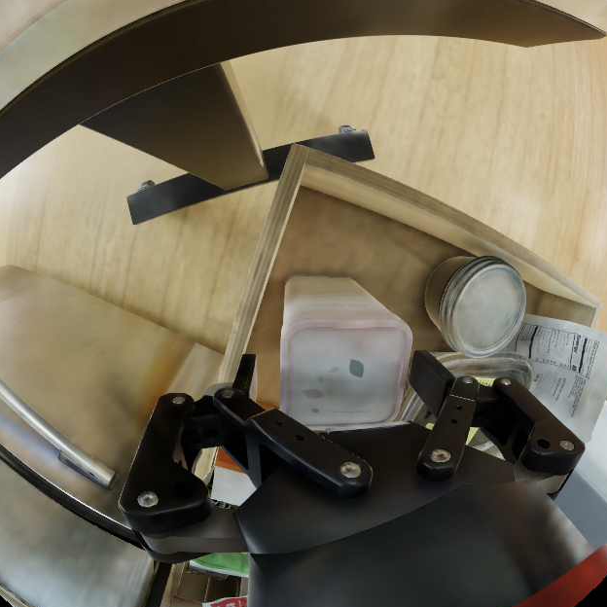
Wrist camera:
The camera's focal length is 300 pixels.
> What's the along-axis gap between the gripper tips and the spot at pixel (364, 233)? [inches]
4.1 inches.
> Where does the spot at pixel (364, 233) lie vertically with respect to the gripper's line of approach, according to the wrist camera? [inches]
2.6 inches up.
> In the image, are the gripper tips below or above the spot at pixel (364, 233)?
Below.
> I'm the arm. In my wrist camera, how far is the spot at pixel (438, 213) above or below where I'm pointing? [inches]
3.3 inches up.
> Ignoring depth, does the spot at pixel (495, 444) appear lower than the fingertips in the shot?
Yes.
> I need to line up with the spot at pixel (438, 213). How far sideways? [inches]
2.7 inches right.
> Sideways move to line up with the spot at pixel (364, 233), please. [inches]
1.7 inches right.
